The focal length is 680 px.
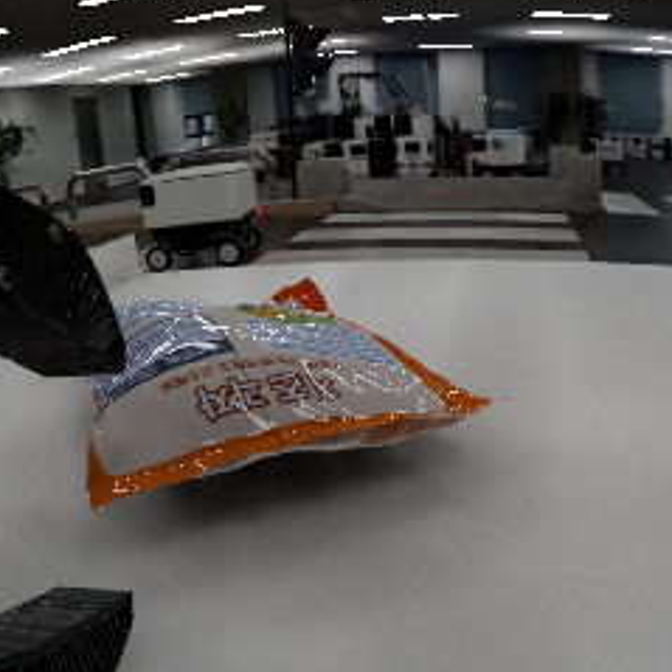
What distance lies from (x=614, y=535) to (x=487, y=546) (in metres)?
0.05

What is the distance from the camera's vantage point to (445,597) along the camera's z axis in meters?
0.20

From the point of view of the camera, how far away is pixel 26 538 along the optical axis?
0.25m

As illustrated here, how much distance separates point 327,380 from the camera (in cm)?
25.2

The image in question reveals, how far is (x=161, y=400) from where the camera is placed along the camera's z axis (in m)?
0.23

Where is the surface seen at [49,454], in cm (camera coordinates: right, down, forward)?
(-14.7, 5.6, 32.1)

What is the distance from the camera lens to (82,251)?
0.16 m

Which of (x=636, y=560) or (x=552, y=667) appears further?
(x=636, y=560)

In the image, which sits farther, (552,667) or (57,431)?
(57,431)

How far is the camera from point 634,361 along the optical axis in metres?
0.38

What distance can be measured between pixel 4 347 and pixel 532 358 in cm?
31.0

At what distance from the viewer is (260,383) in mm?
242

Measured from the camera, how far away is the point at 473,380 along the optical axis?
365mm

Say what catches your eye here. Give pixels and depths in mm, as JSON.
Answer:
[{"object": "orange snack bag", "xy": [336, 386], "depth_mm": 251}]

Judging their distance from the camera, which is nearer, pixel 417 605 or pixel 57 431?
pixel 417 605

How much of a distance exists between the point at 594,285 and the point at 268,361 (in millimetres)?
393

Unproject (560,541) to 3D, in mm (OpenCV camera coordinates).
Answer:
(79, 70, 220)

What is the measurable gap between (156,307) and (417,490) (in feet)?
0.44
